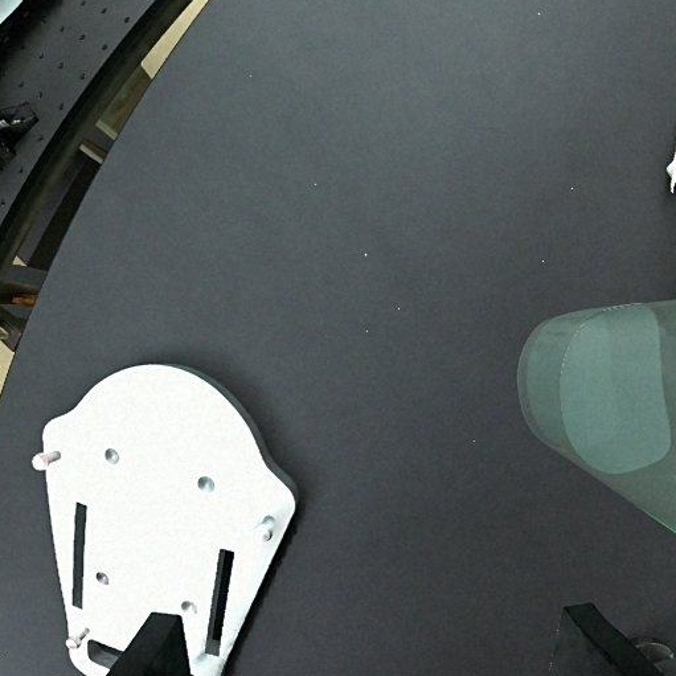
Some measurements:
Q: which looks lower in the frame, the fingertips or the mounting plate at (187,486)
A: the fingertips
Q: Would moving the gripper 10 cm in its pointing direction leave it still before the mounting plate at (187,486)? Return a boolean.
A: true
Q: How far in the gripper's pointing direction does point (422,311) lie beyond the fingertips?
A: 21.5 cm
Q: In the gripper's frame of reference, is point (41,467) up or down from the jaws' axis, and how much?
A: down by 1.1 cm
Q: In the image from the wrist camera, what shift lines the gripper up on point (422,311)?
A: right by 4.3 cm, up by 9.5 cm
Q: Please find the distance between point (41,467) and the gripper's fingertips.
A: 27.4 cm
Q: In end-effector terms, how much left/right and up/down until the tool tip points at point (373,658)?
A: right by 1.3 cm, down by 16.7 cm
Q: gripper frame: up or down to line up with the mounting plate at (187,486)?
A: down
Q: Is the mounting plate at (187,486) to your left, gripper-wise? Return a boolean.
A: true
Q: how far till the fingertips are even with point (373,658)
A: 22.2 cm
